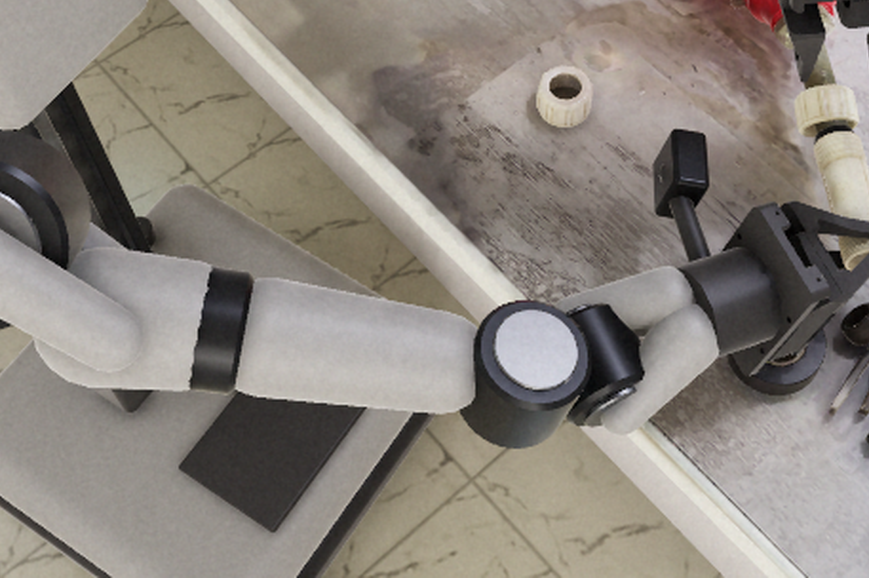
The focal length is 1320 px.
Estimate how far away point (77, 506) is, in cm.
160.0
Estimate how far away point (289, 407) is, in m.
1.665
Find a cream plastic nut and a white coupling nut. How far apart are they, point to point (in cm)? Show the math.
Cream plastic nut: pixel (573, 115), depth ≈ 92.8 cm
White coupling nut: pixel (816, 105), depth ≈ 86.3 cm
Difference across the image ≈ 15.6 cm
Depth difference = 92.8 - 86.3 = 6.5 cm
Distance = √(difference across the image² + depth difference²) = √(15.6² + 6.5²) = 16.9 cm
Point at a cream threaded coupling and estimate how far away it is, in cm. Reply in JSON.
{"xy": [849, 183], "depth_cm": 82.9}
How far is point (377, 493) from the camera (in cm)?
173.3
